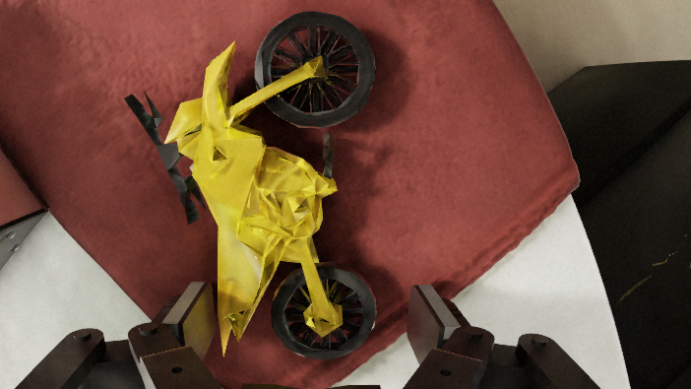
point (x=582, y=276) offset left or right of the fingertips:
right 124 millimeters
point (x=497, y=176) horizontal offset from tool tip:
right 71 millimeters
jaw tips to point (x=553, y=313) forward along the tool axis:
11 millimeters
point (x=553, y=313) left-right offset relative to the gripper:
right 111 millimeters
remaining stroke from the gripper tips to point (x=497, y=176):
6 millimeters
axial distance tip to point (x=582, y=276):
11 millimeters
